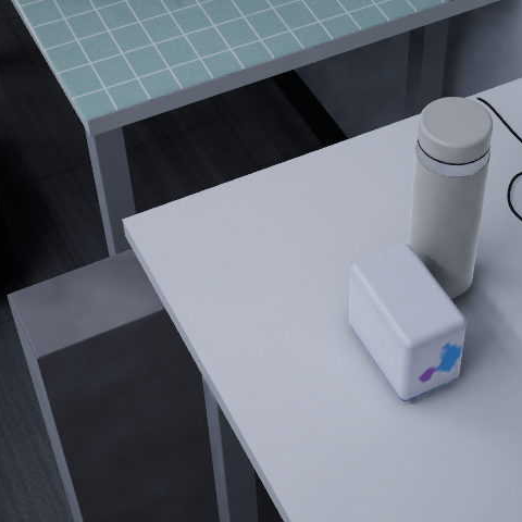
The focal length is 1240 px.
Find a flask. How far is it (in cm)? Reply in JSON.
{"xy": [433, 223], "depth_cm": 115.3}
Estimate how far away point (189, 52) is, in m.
1.484
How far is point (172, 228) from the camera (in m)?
1.296
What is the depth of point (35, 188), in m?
2.375
